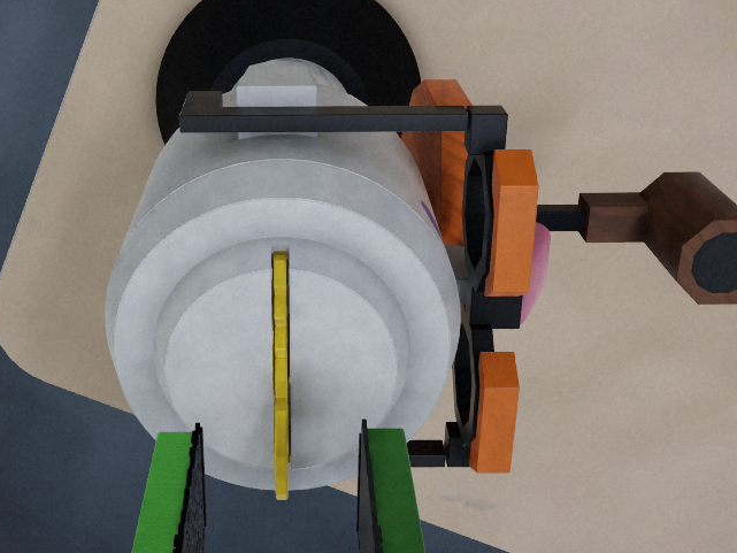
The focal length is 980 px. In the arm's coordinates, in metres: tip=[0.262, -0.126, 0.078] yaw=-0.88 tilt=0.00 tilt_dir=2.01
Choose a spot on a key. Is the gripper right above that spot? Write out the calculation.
Key: pixel (281, 401)
Spot straight below the gripper: (283, 388)
Error right in the picture ≈ 0.000 m
Error up in the picture ≈ -0.003 m
Picture right, in the arm's axes = (cos(yaw), sin(yaw)) = (cos(-0.88), sin(-0.88)) = (0.637, -0.771)
Picture up, in the arm's axes = (-sin(yaw), cos(yaw)) = (0.771, 0.637)
Move = error right * picture right + error up * picture up = 0.000 * (0.637, -0.771) + (-0.003) * (0.771, 0.637) = (-0.002, -0.002) m
Goal = tip + move = (0.262, -0.126) + (-0.002, -0.002) = (0.260, -0.128) m
Length of the move = sqrt((-0.002)^2 + (-0.002)^2) = 0.003 m
Lined up (within 0.02 m)? 0.003 < 0.02, so yes
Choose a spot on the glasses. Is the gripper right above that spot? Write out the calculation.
Glasses: pixel (500, 285)
Spot straight below the gripper: (283, 388)
Error right in the picture ≈ 0.047 m
Error up in the picture ≈ 0.014 m
Picture right, in the arm's axes = (cos(yaw), sin(yaw)) = (cos(-0.88), sin(-0.88)) = (0.637, -0.771)
Picture up, in the arm's axes = (-sin(yaw), cos(yaw)) = (0.771, 0.637)
Move = error right * picture right + error up * picture up = 0.047 * (0.637, -0.771) + 0.014 * (0.771, 0.637) = (0.041, -0.027) m
Goal = tip + move = (0.262, -0.126) + (0.041, -0.027) = (0.303, -0.153) m
Length of the move = sqrt(0.041^2 + (-0.027)^2) = 0.049 m
Lined up (within 0.02 m)? 0.049 >= 0.02, so no
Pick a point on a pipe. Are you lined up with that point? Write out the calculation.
Pipe: pixel (707, 229)
Spot straight below the gripper: (283, 388)
Error right in the picture ≈ 0.106 m
Error up in the picture ≈ 0.011 m
Picture right, in the arm's axes = (cos(yaw), sin(yaw)) = (cos(-0.88), sin(-0.88)) = (0.637, -0.771)
Picture up, in the arm's axes = (-sin(yaw), cos(yaw)) = (0.771, 0.637)
Move = error right * picture right + error up * picture up = 0.106 * (0.637, -0.771) + 0.011 * (0.771, 0.637) = (0.076, -0.075) m
Goal = tip + move = (0.262, -0.126) + (0.076, -0.075) = (0.338, -0.201) m
Length of the move = sqrt(0.076^2 + (-0.075)^2) = 0.107 m
Lined up (within 0.02 m)? 0.107 >= 0.02, so no
